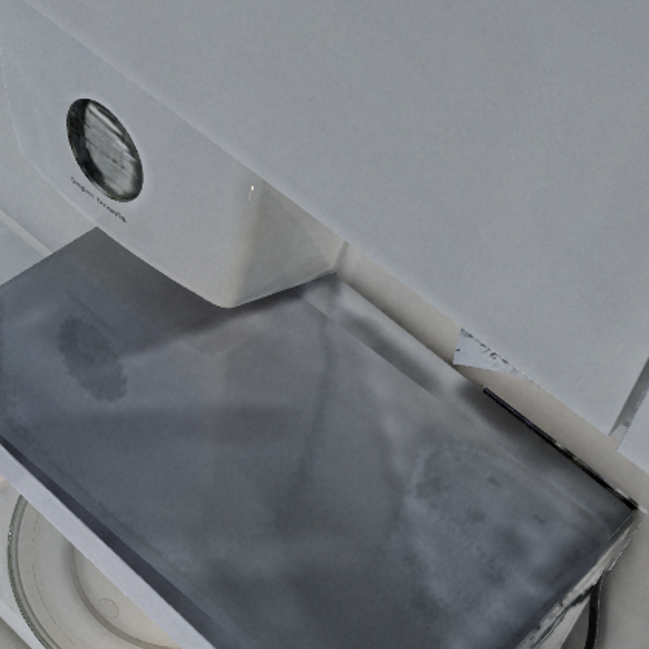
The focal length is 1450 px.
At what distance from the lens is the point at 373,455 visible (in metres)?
0.992

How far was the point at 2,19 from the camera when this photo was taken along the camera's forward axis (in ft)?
3.213

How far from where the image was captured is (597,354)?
20.62 inches

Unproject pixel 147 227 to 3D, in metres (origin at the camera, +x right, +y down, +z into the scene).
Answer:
(-0.121, -0.066, 0.993)

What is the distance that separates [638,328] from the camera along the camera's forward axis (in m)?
0.502

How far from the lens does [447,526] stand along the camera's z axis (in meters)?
0.965

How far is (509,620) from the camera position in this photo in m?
0.928

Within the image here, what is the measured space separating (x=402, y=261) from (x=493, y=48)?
0.389 ft

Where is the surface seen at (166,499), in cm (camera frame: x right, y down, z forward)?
(-10.1, 11.2, 94.6)

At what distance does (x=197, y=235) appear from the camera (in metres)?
0.964

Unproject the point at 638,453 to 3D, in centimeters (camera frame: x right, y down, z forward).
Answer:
(11.6, 4.7, 53.3)

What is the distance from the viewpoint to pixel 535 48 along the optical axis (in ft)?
1.522

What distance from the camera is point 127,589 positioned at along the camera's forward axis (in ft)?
3.066
